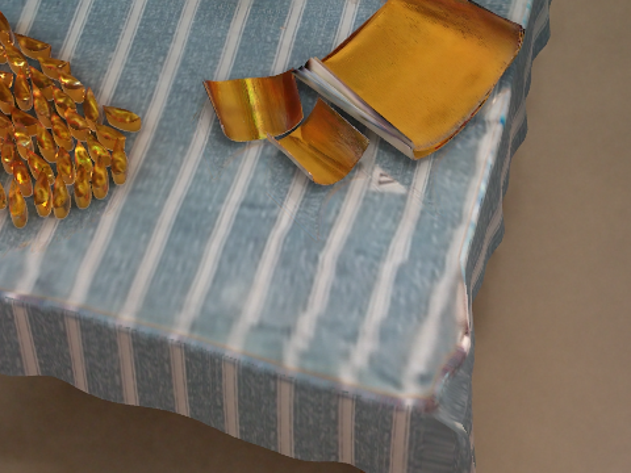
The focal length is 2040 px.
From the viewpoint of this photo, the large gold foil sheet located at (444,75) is 2.85 m away.
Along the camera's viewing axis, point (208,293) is 2.64 m out.
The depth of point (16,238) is 2.71 m.
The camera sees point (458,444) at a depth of 2.57 m.
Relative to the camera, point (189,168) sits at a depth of 2.77 m.
